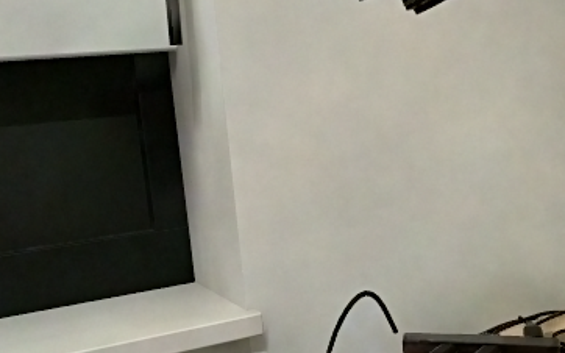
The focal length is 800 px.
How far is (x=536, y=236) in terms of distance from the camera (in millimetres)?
825

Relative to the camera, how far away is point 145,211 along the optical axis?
2.707ft

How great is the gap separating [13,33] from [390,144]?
1.142 ft

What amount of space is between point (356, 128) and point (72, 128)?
0.913 feet

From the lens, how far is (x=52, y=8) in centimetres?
72.8

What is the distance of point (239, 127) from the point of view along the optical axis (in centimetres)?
68.5

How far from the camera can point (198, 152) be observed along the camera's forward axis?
0.760 meters

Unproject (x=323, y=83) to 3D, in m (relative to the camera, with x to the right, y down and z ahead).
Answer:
(0.037, -0.081, 0.715)

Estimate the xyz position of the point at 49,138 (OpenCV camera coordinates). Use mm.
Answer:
(-224, -36, 784)

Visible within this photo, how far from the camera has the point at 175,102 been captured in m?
0.808

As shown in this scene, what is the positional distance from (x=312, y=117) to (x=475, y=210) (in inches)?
7.96

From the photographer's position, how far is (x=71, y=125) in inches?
31.16

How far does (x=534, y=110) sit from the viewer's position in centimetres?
81.3

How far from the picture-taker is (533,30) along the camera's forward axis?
80.6cm

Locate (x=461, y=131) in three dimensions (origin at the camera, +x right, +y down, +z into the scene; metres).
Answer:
(0.175, -0.043, 0.778)

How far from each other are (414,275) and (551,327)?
16.8 centimetres
